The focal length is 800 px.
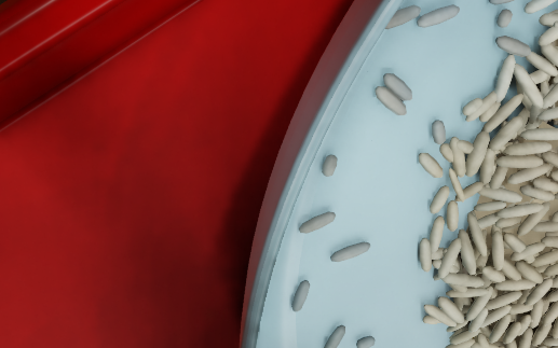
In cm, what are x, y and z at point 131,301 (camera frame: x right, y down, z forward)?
(-2.1, 1.8, 11.3)

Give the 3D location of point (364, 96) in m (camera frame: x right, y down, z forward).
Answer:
(0.012, -0.011, 0.108)

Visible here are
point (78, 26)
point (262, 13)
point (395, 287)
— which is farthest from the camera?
point (395, 287)

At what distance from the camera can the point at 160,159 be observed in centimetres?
10.5

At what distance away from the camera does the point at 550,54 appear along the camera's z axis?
0.114 metres

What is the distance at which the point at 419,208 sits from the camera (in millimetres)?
122

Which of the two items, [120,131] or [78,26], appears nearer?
[78,26]

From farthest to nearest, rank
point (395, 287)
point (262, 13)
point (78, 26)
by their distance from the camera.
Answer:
point (395, 287) → point (262, 13) → point (78, 26)

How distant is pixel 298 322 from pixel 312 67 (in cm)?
4.1

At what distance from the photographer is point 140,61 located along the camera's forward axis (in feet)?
0.320

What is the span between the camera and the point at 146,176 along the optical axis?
105 mm

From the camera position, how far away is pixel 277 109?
0.108m

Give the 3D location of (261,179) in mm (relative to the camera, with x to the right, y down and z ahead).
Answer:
(-2, 1, 112)

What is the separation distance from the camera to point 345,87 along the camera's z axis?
83mm

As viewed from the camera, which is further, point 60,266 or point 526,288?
point 526,288

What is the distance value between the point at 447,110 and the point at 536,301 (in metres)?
0.039

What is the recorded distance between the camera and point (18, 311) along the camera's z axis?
107mm

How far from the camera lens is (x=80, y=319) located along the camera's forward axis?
11.2 centimetres

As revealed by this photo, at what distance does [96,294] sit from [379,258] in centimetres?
4.3

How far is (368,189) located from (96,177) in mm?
39

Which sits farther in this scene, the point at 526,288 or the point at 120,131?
the point at 526,288

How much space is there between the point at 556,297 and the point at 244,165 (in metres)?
0.059
